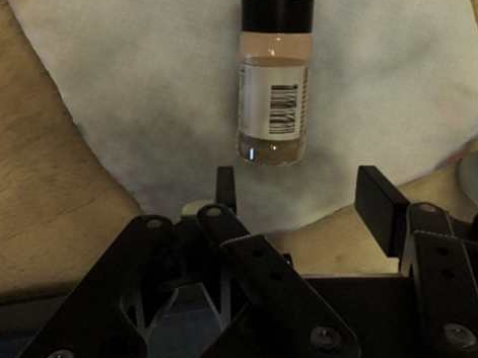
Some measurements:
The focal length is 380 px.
**Where does the container @ (265, 62) sit relative to the end effector, in its frame, along all three axes? Answer in millimeters.**
It needs 7 mm left, 44 mm up and 68 mm forward.

